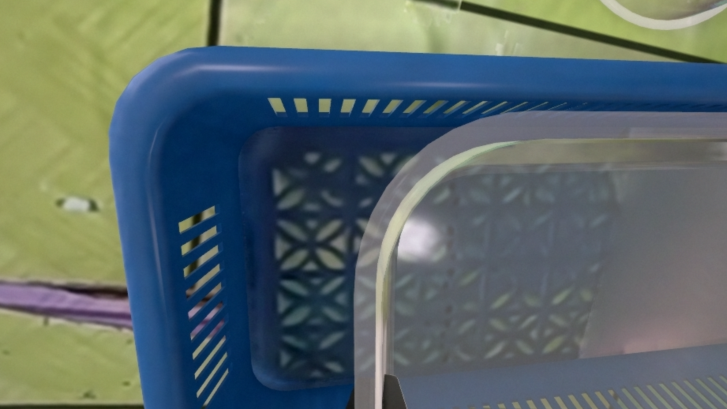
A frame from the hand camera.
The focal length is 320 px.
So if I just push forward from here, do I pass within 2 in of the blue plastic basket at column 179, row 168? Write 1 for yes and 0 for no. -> 0
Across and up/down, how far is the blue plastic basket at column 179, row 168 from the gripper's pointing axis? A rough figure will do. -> 6 cm to the left, then 6 cm up
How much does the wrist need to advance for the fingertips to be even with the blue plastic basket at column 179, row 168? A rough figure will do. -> approx. 2 cm
